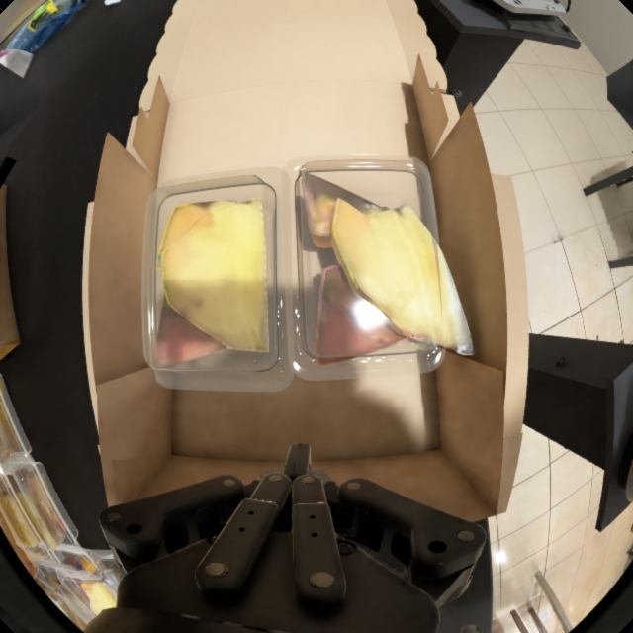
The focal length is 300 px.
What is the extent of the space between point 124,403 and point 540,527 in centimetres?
190.9

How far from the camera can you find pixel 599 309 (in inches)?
39.03

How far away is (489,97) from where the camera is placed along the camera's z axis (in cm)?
100.0

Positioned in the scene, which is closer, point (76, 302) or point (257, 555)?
point (257, 555)

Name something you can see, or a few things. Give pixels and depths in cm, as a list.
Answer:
- clear plastic container (370, 283): 14.3 cm
- furniture (620, 179): 72.8 cm

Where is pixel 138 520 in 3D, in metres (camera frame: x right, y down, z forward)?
(-0.057, 0.066, 0.070)

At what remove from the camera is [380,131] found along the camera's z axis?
19.6cm

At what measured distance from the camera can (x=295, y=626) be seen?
0.135ft

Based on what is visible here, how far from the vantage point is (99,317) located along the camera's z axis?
131 mm

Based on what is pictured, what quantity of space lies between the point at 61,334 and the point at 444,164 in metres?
0.342

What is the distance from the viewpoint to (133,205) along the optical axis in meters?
0.164

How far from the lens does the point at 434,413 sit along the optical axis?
19.9 cm

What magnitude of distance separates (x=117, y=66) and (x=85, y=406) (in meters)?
0.364

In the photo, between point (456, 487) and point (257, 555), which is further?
point (456, 487)

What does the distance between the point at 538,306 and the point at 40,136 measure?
1493 millimetres

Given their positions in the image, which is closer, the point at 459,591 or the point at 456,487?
the point at 459,591

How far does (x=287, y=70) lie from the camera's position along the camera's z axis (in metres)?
0.195

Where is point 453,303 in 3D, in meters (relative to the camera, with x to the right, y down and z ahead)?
(0.074, -0.007, 0.150)
